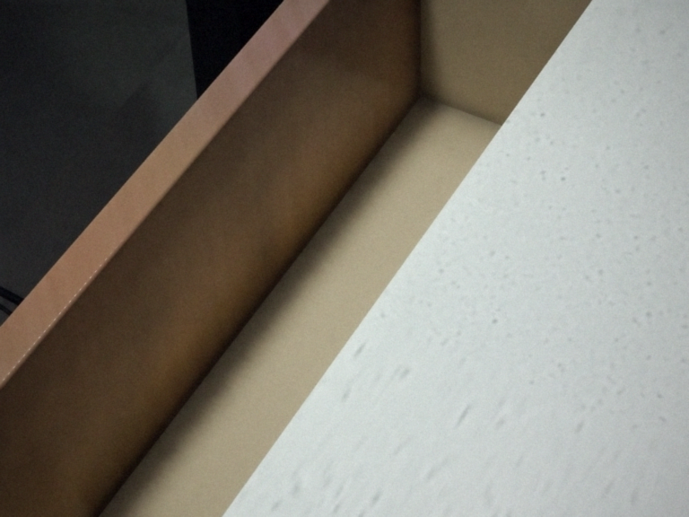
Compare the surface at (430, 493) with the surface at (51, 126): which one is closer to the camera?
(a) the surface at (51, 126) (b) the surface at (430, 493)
(b) the surface at (430, 493)
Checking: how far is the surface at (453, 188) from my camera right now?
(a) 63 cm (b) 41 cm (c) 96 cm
(c) 96 cm
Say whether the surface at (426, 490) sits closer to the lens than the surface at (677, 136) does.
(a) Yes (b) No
(a) Yes
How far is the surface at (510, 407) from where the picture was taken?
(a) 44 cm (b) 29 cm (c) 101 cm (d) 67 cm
(d) 67 cm
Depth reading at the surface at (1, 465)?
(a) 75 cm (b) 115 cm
(a) 75 cm
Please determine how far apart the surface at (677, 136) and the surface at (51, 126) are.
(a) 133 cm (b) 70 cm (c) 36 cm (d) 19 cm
(a) 133 cm
